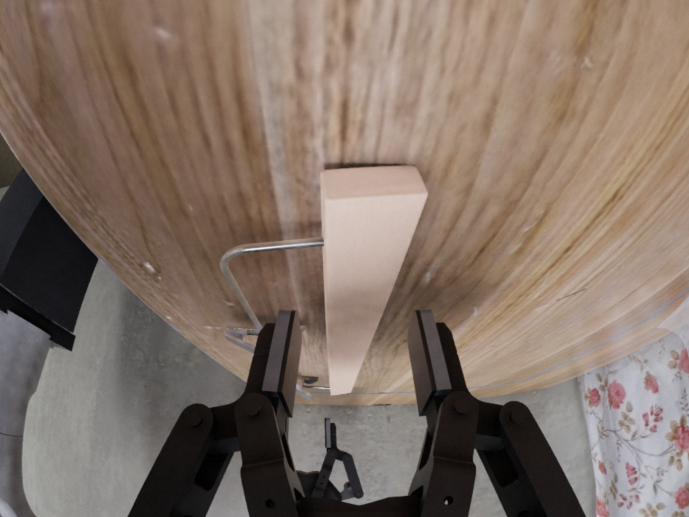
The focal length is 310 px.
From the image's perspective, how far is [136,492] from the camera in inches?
19.28

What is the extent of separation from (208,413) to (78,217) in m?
0.10

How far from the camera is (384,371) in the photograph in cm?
31.6

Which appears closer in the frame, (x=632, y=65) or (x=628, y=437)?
(x=632, y=65)

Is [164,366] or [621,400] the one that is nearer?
[621,400]

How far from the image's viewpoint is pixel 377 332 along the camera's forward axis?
20.4 cm

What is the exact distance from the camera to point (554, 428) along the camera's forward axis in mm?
621

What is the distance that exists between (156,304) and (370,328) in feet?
0.45

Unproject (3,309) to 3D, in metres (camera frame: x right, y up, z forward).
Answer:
(-0.370, -0.052, 0.180)

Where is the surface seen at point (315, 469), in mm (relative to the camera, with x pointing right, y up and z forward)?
(-67, -477, 582)

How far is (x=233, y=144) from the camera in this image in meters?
0.08

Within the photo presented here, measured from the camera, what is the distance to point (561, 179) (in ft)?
0.27

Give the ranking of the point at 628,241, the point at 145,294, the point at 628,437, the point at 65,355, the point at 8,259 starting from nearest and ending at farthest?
the point at 628,241 < the point at 145,294 < the point at 8,259 < the point at 628,437 < the point at 65,355

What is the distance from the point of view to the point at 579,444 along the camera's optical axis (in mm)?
586

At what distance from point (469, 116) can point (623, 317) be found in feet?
0.96

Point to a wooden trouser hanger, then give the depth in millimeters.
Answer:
(392, 203), 77 millimeters

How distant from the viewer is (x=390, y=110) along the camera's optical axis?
0.07 meters

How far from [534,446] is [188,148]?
0.441 feet
